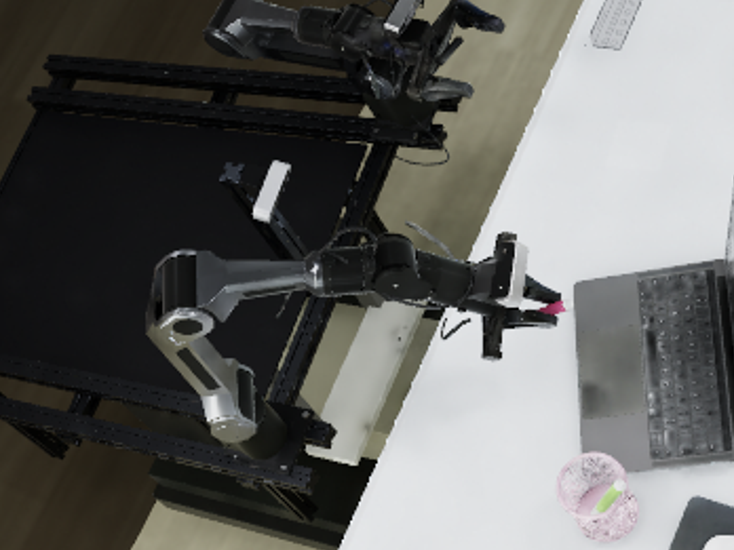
camera to the pink pen holder located at (621, 513) distance pls
1.9 m.
I need to know: is pixel (39, 161) nearer the camera than the open grey laptop located at (692, 384) is? Answer yes or no.
No.
Guess how far pixel (680, 399) is from the lens.
1.9 m.
Pixel (133, 167) or pixel (425, 24): which one is farther away from the camera?
Pixel (133, 167).
From the viewpoint of this shot, is pixel (64, 152) under 6 m away? Answer yes or no.
Yes.
Where along the depth axis is pixel (165, 74), counting from the camera?
2.6 m.
need distance the pink pen holder located at (621, 513) to the open grey laptop located at (692, 384)
0.2 m.
How far away from the viewer does pixel (76, 175) sit?
2.5 m.
